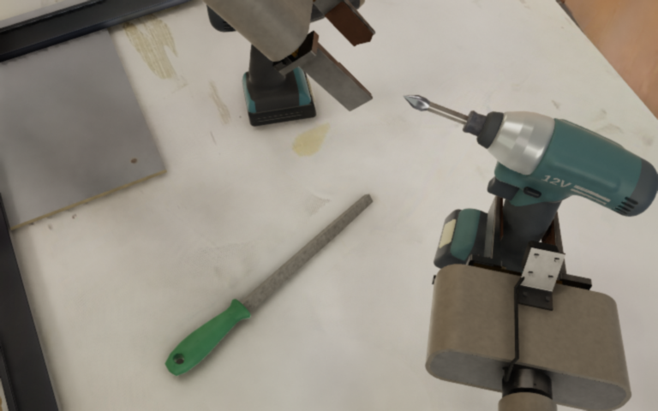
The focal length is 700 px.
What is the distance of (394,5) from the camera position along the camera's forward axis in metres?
1.019

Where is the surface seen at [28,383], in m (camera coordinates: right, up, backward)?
(-0.307, -0.182, -0.717)

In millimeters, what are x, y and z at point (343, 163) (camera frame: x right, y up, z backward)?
(18, 52, -879)

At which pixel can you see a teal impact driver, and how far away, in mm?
(549, 157), 536 mm

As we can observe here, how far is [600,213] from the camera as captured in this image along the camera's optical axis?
0.843 meters

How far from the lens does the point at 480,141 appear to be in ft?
1.823

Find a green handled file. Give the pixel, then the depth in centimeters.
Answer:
(200,341), 73.8 centimeters

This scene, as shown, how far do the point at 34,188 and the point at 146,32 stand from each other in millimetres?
283

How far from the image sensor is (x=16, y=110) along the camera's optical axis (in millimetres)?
912

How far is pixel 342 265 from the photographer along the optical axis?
31.80 inches

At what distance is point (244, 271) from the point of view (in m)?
0.804

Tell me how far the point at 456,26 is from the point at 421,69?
0.098 metres

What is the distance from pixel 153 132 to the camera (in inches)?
35.56

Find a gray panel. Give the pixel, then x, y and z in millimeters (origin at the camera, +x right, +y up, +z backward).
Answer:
[81,139], at (-313, 83, -888)

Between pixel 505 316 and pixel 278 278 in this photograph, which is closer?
pixel 505 316

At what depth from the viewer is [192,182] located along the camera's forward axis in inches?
34.04

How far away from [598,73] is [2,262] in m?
0.790

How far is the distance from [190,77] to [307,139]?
0.624ft

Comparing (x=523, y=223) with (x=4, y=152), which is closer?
(x=523, y=223)

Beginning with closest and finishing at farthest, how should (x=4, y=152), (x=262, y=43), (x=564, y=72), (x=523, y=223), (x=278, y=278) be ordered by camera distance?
(x=262, y=43)
(x=523, y=223)
(x=278, y=278)
(x=4, y=152)
(x=564, y=72)
